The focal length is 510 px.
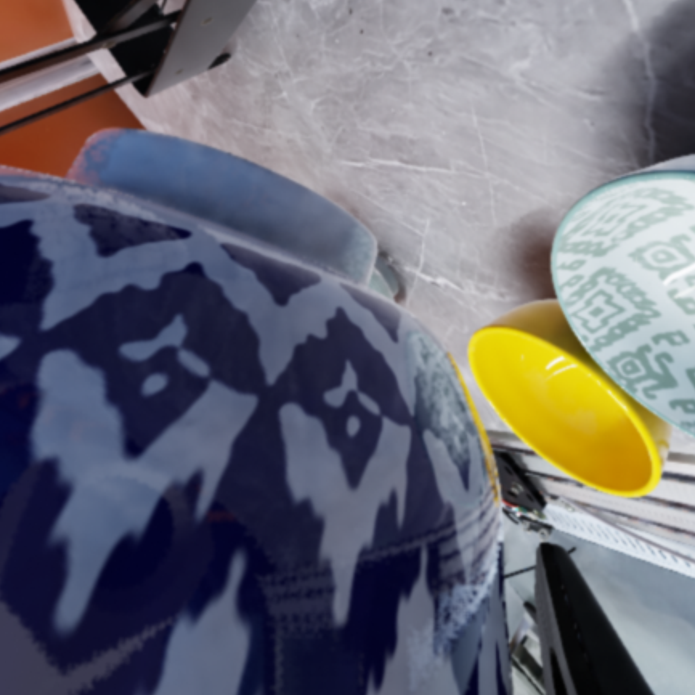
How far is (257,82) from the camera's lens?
1.293ft

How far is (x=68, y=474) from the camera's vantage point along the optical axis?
3.6 cm

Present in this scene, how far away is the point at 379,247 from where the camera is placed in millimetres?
425

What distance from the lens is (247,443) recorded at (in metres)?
0.040

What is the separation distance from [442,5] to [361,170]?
162 mm

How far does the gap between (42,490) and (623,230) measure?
0.643 feet

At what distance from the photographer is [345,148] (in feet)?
1.170

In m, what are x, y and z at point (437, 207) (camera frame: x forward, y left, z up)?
(0.316, -0.060, 0.093)

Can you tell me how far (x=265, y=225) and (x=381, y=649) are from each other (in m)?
0.046

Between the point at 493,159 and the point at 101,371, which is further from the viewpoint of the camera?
the point at 493,159

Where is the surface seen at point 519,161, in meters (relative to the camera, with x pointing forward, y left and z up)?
(0.231, -0.087, 0.095)

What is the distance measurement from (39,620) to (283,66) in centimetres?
38.2

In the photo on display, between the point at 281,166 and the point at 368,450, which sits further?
the point at 281,166

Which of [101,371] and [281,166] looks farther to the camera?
[281,166]

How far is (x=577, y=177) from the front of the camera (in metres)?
0.209

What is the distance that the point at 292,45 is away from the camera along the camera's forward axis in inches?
12.58

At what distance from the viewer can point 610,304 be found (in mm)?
194
